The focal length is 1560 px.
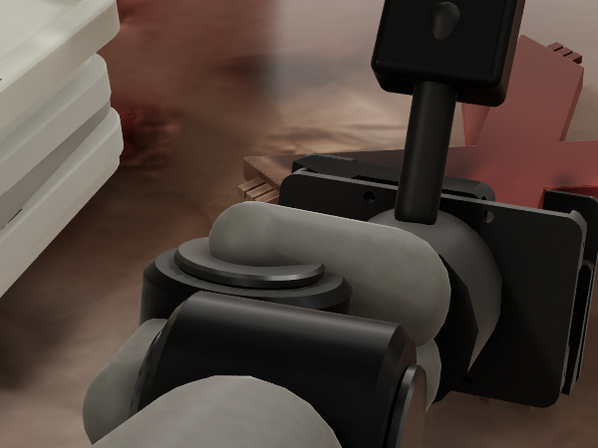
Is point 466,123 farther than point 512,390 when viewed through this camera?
Yes

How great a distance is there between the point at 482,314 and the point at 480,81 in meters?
0.07

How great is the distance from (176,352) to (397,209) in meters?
0.15

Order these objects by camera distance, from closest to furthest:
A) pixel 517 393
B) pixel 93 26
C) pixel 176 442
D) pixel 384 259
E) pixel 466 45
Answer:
pixel 176 442, pixel 384 259, pixel 466 45, pixel 517 393, pixel 93 26

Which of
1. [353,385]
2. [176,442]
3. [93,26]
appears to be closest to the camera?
[176,442]

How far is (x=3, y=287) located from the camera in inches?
25.72

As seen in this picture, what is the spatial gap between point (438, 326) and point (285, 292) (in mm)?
66

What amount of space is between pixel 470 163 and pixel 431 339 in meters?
0.21

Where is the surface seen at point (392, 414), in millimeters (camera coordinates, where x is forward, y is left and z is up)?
(355, -21, -43)

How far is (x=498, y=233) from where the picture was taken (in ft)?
1.67

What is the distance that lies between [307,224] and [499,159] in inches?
10.02

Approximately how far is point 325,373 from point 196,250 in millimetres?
88

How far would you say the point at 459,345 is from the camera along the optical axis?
1.551ft

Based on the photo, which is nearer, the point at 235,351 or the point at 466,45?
the point at 235,351

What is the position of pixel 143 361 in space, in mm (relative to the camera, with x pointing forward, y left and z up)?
(369, 37, -33)

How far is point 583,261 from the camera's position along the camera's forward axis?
52.9cm

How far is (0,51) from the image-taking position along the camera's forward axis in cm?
63.7

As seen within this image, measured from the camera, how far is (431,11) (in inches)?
19.30

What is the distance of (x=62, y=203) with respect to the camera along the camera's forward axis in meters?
0.68

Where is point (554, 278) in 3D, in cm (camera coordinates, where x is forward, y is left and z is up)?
(50.6, -8.3, -1.8)

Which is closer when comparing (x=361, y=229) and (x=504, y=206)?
(x=361, y=229)

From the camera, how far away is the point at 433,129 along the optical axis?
0.49m

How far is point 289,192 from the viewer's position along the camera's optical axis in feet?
1.73
